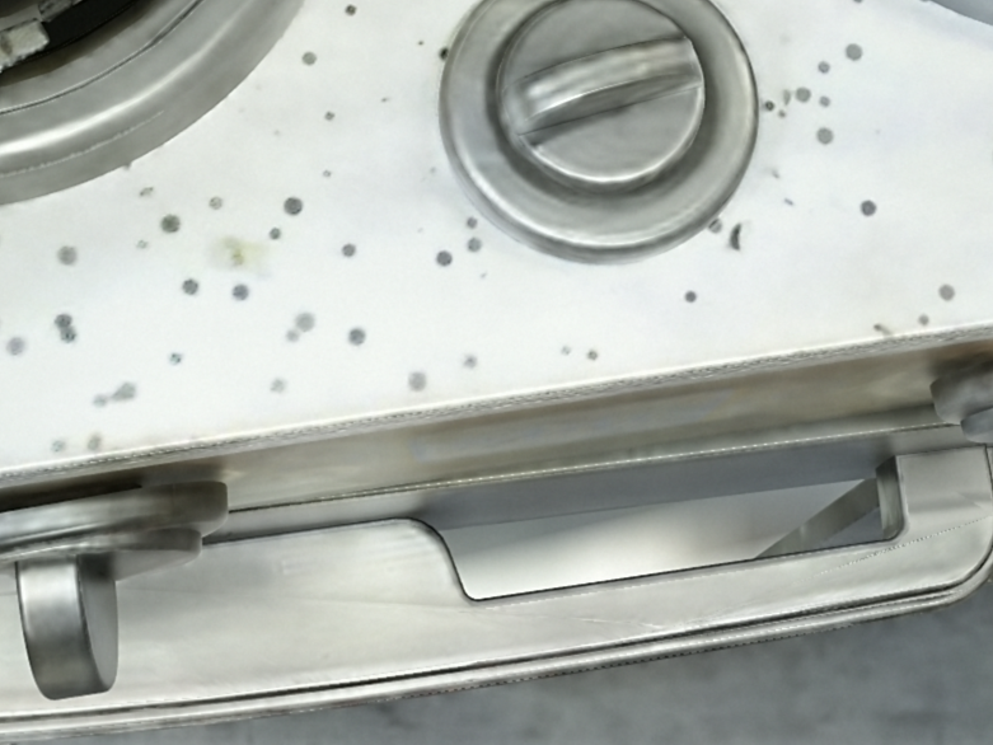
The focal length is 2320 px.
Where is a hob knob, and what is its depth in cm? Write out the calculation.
Position in the image: (582, 75)
Endpoints: (505, 55), (696, 132)
Span in the image = √((696 - 505)² + (132 - 55)²) = 206 px
Real span ≈ 3.4 cm
Distance = focal length · real span / span in the image = 2320 · 3.4 / 206 = 38.3 cm
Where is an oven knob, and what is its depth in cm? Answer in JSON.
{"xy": [52, 635], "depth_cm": 38.9}
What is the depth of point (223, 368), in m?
0.37
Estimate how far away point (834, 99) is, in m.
0.40
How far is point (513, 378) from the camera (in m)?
0.38
